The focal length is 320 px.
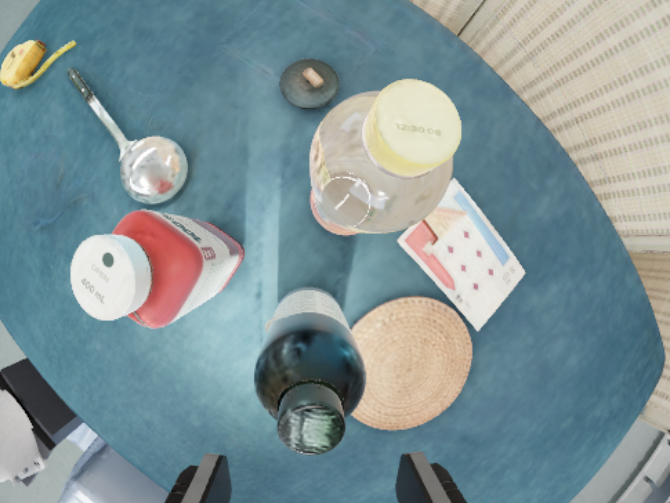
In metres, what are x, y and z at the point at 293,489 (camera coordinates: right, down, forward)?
(-0.045, 0.299, 0.315)

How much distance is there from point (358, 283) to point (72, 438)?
3.370ft

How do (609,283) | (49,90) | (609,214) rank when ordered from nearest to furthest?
(49,90) → (609,283) → (609,214)

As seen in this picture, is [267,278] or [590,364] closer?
[267,278]

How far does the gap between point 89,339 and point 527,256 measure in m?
0.532

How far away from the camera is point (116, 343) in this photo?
0.951 ft

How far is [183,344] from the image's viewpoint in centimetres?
29.7

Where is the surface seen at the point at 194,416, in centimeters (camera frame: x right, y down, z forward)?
(-15.8, 19.0, 30.1)

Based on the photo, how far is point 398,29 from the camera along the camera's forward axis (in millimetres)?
304

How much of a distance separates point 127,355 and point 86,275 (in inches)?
9.56

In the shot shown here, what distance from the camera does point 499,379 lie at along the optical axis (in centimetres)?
33.2

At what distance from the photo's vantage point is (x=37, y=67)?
25.9cm

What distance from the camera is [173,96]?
285 mm

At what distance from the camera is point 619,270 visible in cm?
34.7

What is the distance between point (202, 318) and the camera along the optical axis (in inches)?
11.75

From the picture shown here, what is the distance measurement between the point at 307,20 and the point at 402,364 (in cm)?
39.6

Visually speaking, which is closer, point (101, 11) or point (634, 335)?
point (101, 11)
